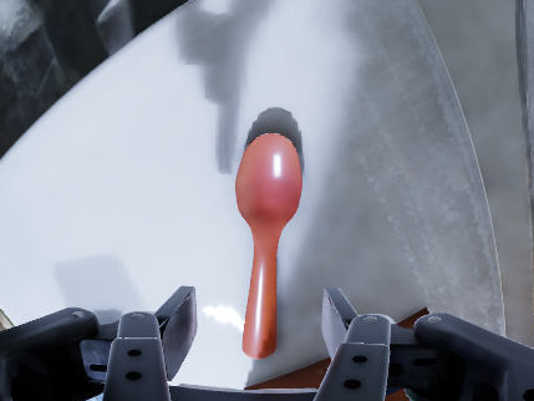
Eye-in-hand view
The forward distance from the fingertips along the gripper's axis to the spot at pixel [489, 187] is 3 cm.
The separation between the fingertips and the spot at pixel [13, 166] measures 18 cm.
The left-right offset of the spot at pixel [489, 187] with respect to the end effector is 14 cm to the right.
Aligning the fingers with the spot at pixel [489, 187], as seen in the wrist camera, takes a vertical move of 5 cm up.
